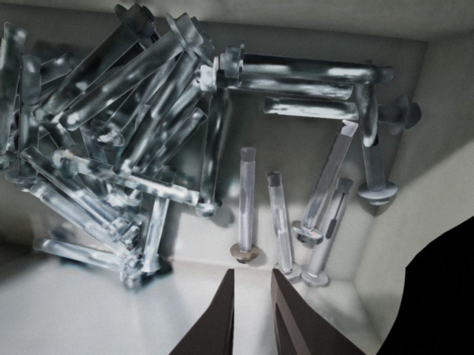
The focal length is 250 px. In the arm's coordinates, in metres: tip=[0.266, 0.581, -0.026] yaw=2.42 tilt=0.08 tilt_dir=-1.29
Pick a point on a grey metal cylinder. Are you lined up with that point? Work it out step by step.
Grey metal cylinder: at (246, 241)
Where the gripper would land: (253, 212)
Offset right in the image ≈ -0.004 m
Offset up in the image ≈ -0.017 m
Image right, in the arm's axes = (cos(yaw), sin(yaw)) = (cos(2.42), sin(2.42)) = (-0.751, 0.661)
Image up, in the arm's axes = (-sin(yaw), cos(yaw)) = (-0.661, -0.751)
Move = offset right × image right + offset up × image up = -0.004 × (-0.751, 0.661) + (-0.017) × (-0.661, -0.751) = (0.014, 0.010) m
Target = tip + move = (0.266, 0.581) + (0.014, 0.010) = (0.280, 0.591) m
Distance to move = √(0.014² + 0.010²) = 0.017 m
Lined up (within 0.02 m)? 0.017 < 0.02, so yes
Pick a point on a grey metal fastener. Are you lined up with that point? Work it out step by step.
Grey metal fastener: at (294, 225)
Where the gripper would land: (253, 212)
Offset right in the image ≈ 0.029 m
Offset up in the image ≈ -0.003 m
Image right, in the arm's axes = (cos(yaw), sin(yaw)) = (cos(2.42), sin(2.42)) = (-0.751, 0.661)
Image up, in the arm's axes = (-sin(yaw), cos(yaw)) = (-0.661, -0.751)
Move = offset right × image right + offset up × image up = 0.029 × (-0.751, 0.661) + (-0.003) × (-0.661, -0.751) = (-0.020, 0.021) m
Target = tip + move = (0.266, 0.581) + (-0.020, 0.021) = (0.246, 0.602) m
Distance to move = √((-0.020)² + 0.021²) = 0.029 m
Lined up (within 0.02 m)? 0.029 ≥ 0.02, so no
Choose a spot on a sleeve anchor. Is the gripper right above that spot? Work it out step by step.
Sleeve anchor: at (71, 158)
Where the gripper would land: (253, 212)
Offset right in the image ≈ -0.105 m
Offset up in the image ≈ 0.049 m
Image right, in the arm's axes = (cos(yaw), sin(yaw)) = (cos(2.42), sin(2.42)) = (-0.751, 0.661)
Image up, in the arm's axes = (-sin(yaw), cos(yaw)) = (-0.661, -0.751)
Move = offset right × image right + offset up × image up = -0.105 × (-0.751, 0.661) + 0.049 × (-0.661, -0.751) = (0.046, -0.106) m
Target = tip + move = (0.266, 0.581) + (0.046, -0.106) = (0.312, 0.475) m
Distance to move = √(0.046² + (-0.106)²) = 0.116 m
Lined up (within 0.02 m)? 0.116 ≥ 0.02, so no
